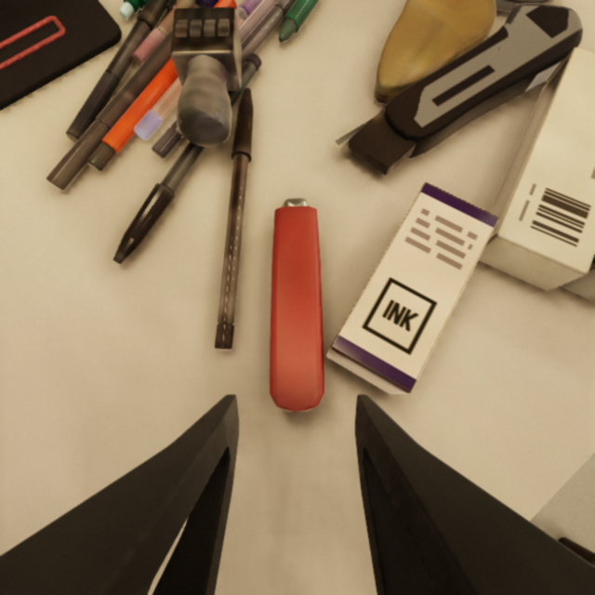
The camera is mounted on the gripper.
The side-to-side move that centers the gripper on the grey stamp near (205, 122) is 0.044 metres to the left.
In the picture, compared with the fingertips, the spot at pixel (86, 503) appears lower.
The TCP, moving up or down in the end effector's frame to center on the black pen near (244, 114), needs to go 0.084 metres up.
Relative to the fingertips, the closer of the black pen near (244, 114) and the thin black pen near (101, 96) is the black pen.
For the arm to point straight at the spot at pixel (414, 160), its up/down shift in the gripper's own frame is 0.062 metres up.
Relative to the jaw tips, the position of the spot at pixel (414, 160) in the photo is higher.
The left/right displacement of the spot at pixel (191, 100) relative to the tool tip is 0.050 metres to the left.
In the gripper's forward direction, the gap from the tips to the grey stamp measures 0.104 metres.
